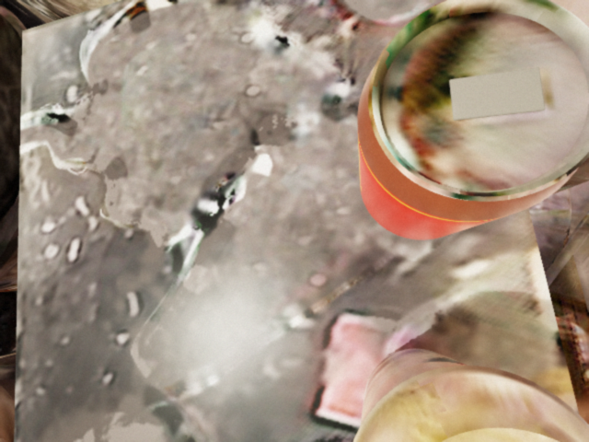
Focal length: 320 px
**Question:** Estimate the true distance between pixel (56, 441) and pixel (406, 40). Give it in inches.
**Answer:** 11.8 in.

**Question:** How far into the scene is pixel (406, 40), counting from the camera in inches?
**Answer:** 3.6 in.

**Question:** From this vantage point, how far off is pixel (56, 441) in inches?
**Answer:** 8.3 in.

